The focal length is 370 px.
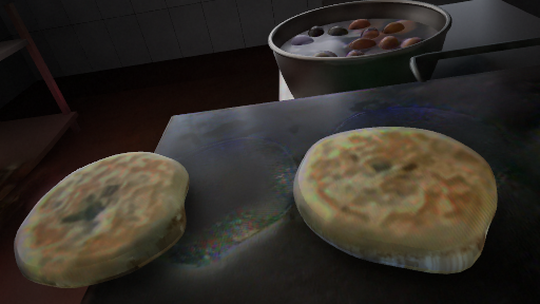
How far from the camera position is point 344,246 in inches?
7.91

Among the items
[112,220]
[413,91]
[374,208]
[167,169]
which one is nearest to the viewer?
[374,208]

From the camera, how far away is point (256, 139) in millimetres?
333

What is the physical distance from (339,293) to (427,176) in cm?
8.8

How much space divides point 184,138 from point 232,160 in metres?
0.072

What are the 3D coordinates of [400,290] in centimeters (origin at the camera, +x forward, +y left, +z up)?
(19.0, -6.8, -7.2)

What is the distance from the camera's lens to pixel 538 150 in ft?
0.852

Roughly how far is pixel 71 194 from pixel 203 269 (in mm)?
120

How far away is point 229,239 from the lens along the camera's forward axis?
0.239m

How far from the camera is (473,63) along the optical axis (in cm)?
70.5

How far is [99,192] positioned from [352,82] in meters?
0.395

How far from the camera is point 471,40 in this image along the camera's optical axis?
0.795m

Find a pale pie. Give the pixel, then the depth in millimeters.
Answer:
[411, 176], 223 millimeters

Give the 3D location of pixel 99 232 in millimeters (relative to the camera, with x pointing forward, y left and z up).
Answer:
(229, 106, -50)

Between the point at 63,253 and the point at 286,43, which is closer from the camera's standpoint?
the point at 63,253

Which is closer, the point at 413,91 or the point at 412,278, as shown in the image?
the point at 412,278

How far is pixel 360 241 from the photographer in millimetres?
195

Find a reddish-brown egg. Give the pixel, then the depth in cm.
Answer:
(355,23), 70.8 cm

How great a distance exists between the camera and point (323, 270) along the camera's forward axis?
0.682 ft
